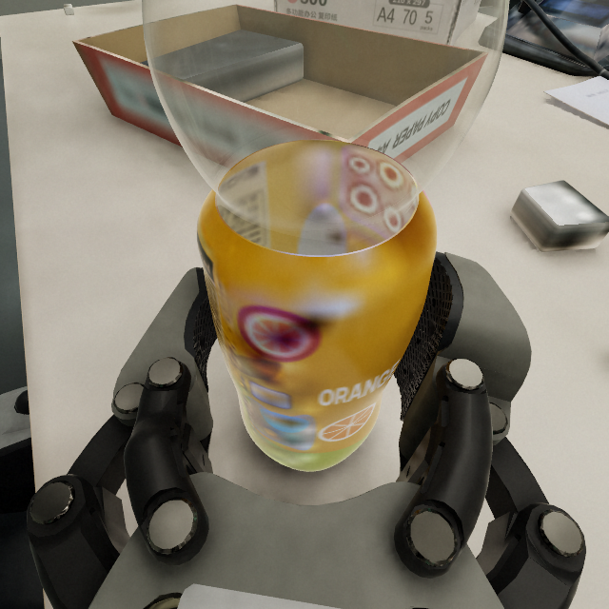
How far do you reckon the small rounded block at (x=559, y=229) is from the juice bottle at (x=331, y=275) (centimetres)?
24.9 centimeters
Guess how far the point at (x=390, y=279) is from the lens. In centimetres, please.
7.6 centimeters
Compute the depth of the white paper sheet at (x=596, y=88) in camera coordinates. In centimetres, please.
45.4 centimeters
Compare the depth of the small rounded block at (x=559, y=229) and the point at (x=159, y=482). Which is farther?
the small rounded block at (x=559, y=229)
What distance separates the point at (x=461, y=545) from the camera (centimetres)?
5.8 centimeters
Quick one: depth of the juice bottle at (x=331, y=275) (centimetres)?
7.3 centimeters
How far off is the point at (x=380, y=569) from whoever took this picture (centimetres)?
6.0 centimeters
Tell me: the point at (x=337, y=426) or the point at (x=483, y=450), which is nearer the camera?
the point at (x=483, y=450)
